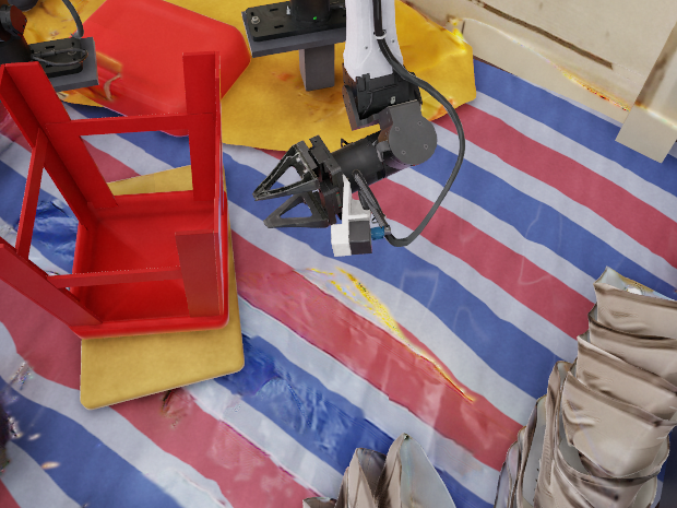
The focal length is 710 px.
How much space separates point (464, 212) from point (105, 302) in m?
0.56

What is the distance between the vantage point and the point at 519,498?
801mm

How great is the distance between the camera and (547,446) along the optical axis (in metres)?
0.82

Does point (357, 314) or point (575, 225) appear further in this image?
point (575, 225)

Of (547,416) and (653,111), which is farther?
(653,111)

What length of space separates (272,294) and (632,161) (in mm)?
631

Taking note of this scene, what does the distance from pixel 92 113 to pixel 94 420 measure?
54.7 centimetres

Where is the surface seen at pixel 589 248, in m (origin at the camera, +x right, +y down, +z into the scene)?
(0.381, -0.008, 1.091)

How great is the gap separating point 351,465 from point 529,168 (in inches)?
22.73

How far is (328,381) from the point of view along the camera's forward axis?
3.226 feet

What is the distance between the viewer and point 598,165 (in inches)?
46.12

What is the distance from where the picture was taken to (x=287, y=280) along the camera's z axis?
1.06m

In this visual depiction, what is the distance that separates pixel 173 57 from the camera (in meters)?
1.20

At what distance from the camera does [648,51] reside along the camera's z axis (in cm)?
108.8

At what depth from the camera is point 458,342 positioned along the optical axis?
3.324 feet

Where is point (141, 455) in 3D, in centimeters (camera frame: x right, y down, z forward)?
(-25.6, 26.0, 93.1)

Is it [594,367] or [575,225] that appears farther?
[575,225]
